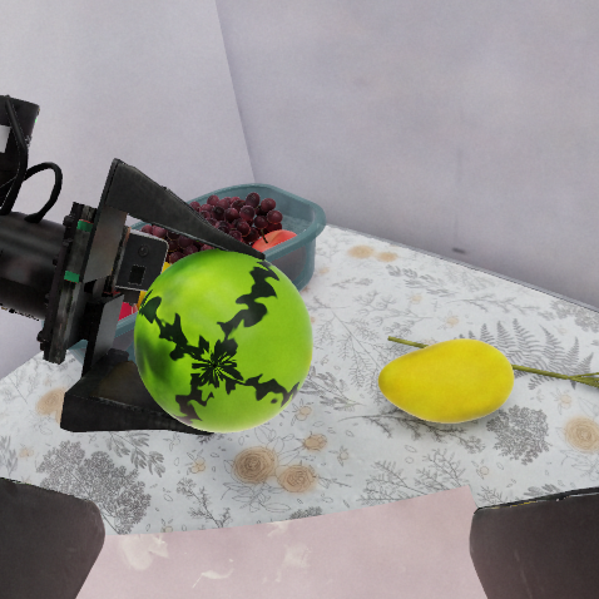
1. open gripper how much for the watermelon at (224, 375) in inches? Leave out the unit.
3.1
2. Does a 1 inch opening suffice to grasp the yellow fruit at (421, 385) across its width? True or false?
False
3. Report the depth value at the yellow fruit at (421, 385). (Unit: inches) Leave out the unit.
13.3
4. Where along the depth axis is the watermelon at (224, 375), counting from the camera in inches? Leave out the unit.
6.8
